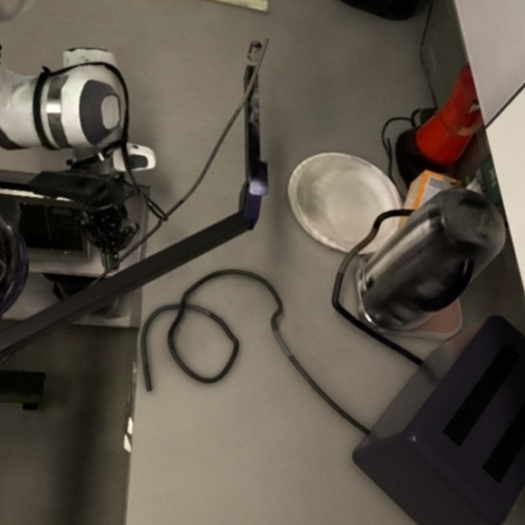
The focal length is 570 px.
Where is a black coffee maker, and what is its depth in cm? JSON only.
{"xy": [391, 10], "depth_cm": 135.9}
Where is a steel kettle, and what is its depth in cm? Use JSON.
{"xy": [467, 228], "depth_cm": 80.1}
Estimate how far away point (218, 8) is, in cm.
129.0
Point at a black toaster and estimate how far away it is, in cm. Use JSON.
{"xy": [480, 403], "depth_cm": 77.0}
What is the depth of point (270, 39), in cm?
127.8
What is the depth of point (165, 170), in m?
1.08
